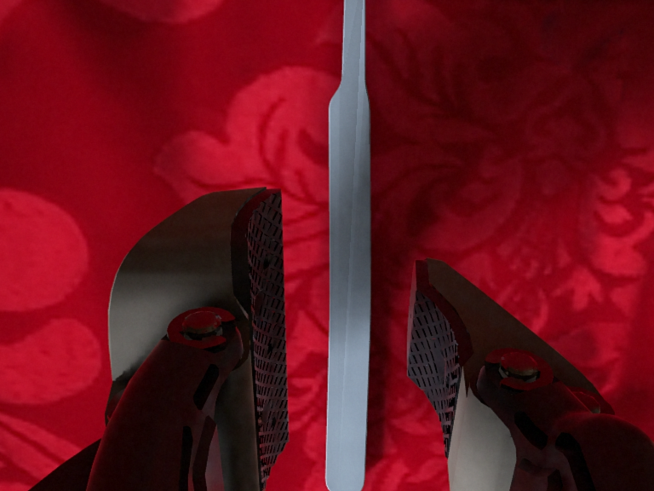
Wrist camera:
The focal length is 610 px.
- How far back from the lens is point (x=148, y=394)?
- ~6.5 cm
- How far back from the lens is point (x=512, y=173)?
- ~14.0 cm
- How far back from the lens is the light grey tweezers at (x=357, y=201)?
- ~13.5 cm
